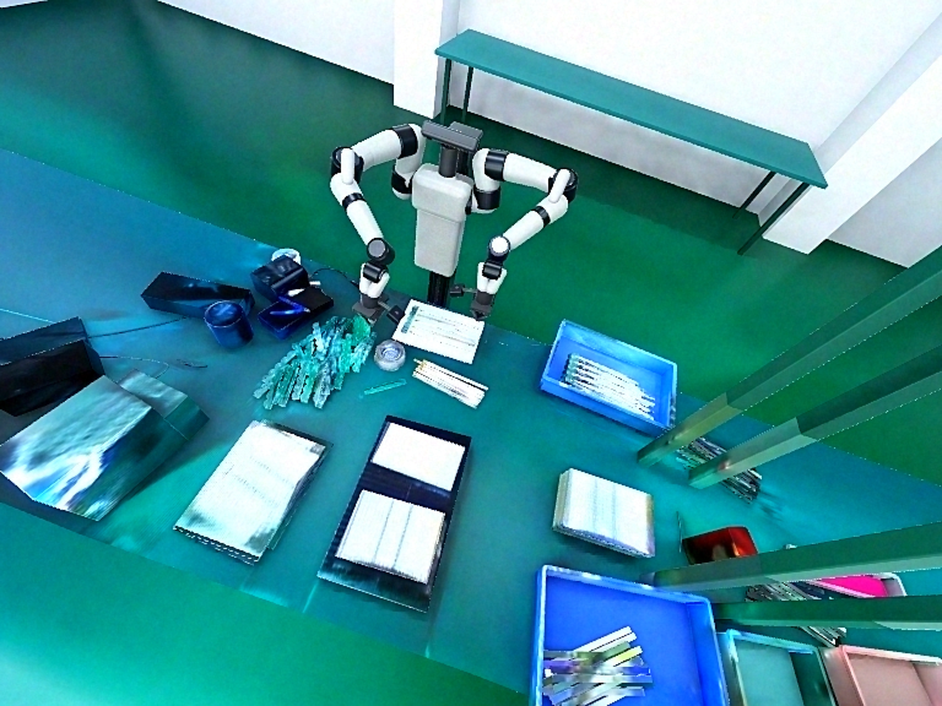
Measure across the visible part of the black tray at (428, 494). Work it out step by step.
Physical size: about 25.9 cm
Opposite edges: (352, 492), (448, 524)
Apparent size = sqrt((448 - 352)^2 + (524 - 492)^2) = 101 px
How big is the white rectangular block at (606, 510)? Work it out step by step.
Physical size: about 24.7 cm
Opposite edges: (564, 496), (653, 526)
Apparent size = sqrt((653 - 564)^2 + (526 - 496)^2) = 94 px
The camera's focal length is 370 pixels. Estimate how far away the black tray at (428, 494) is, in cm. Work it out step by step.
Distance from the camera = focal length * physical size / apparent size = 370 * 25.9 / 101 = 94.9 cm
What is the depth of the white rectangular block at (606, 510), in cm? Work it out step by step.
Distance from the camera = focal length * physical size / apparent size = 370 * 24.7 / 94 = 97.2 cm
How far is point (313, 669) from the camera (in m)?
1.33
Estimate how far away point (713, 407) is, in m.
0.91
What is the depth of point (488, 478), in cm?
107.0
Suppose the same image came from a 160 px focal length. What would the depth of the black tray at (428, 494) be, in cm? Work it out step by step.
Distance from the camera = focal length * physical size / apparent size = 160 * 25.9 / 101 = 41.0 cm
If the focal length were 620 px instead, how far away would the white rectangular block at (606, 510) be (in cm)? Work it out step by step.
Distance from the camera = focal length * physical size / apparent size = 620 * 24.7 / 94 = 162.9 cm
